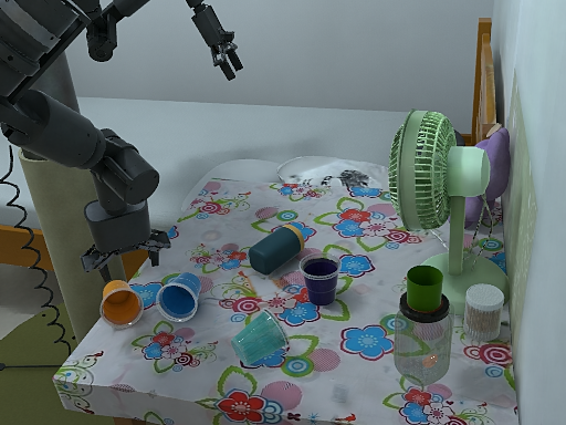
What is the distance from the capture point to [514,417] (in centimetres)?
92.7

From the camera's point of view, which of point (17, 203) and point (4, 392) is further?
point (17, 203)

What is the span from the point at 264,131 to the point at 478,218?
123.9 centimetres

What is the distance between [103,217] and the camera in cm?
98.0

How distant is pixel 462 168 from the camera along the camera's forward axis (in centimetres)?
107.1

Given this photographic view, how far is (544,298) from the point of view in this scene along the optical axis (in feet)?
2.590

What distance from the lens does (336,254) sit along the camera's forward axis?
1.325m

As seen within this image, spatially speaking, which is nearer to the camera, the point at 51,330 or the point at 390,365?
the point at 390,365

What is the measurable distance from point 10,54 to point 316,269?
2.446 feet

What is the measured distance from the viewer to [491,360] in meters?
1.030

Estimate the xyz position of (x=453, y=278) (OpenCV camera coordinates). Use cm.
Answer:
(32.0, 12.3, 118.3)

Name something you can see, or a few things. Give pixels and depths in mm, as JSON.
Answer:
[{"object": "light green desk fan", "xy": [407, 183], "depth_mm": 1052}, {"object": "glass jar mug", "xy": [423, 348], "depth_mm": 940}, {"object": "purple plastic cup", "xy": [322, 286], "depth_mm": 1147}, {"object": "dark teal cup", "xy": [289, 239], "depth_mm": 1283}, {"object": "orange plastic cup", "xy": [126, 304], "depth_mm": 1222}, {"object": "turquoise clear plastic cup", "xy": [251, 343], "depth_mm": 1034}]

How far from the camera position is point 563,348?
66.6cm

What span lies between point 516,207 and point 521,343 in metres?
0.279

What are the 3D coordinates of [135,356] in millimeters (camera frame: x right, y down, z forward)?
(-257, 251, 1099)

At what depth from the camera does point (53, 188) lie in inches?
52.87

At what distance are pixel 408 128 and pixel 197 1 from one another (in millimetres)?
939

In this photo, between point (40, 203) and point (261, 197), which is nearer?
point (40, 203)
